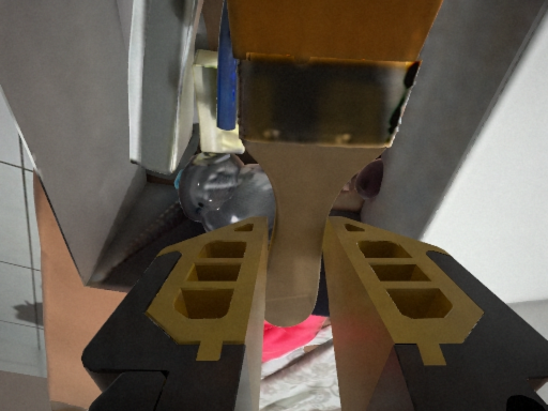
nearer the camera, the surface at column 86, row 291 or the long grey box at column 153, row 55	long grey box at column 153, row 55
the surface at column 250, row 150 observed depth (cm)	8.9
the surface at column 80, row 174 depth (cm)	20.7
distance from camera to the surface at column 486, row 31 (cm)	13.5
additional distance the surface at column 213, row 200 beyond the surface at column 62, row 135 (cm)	5.7
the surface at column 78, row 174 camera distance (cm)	20.5
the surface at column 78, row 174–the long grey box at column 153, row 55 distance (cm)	8.1
